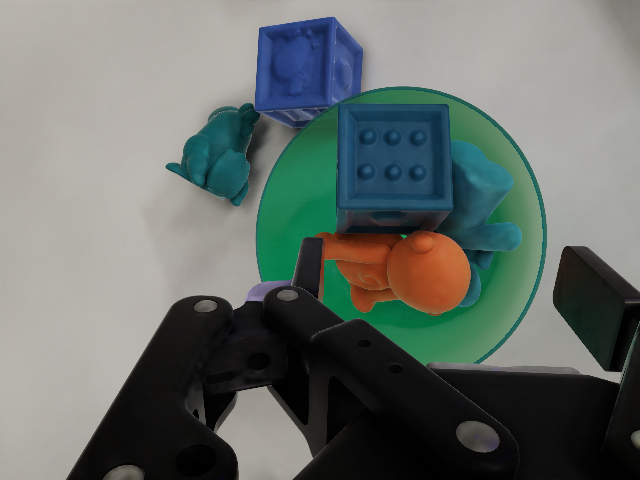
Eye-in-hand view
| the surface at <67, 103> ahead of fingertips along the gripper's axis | 31.4 cm |
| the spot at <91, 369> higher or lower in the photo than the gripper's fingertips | lower |
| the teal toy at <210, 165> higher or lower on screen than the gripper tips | higher |
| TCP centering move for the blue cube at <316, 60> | 4.9 cm left, 5.4 cm up |
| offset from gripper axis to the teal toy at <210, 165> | 12.4 cm left, 1.6 cm down |
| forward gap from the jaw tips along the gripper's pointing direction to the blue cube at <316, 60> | 16.6 cm |
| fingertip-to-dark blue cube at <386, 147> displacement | 1.1 cm left, 1.9 cm up, 8.3 cm forward |
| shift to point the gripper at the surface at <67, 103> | 29.2 cm left, 0.8 cm up |
